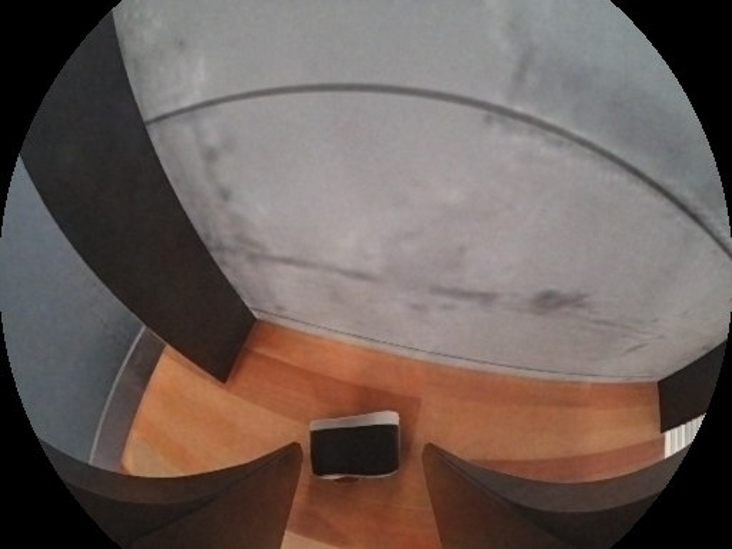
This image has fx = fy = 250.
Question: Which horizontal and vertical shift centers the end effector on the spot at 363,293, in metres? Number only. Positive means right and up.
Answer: (0.001, 0.067)

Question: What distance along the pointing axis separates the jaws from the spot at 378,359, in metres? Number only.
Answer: 0.045

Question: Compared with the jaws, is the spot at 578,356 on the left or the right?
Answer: right

